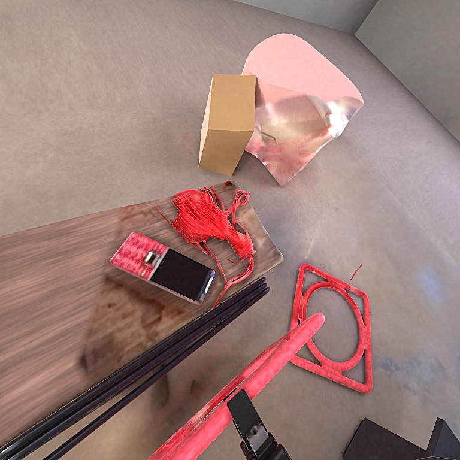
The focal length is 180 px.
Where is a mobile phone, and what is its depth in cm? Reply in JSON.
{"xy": [177, 274], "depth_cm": 22.7}
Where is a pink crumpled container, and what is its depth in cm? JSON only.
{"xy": [287, 102], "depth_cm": 62.5}
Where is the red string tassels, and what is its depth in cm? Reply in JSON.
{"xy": [196, 208], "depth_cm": 28.0}
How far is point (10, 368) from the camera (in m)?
0.17
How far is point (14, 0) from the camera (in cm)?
74.8
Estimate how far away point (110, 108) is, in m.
0.69
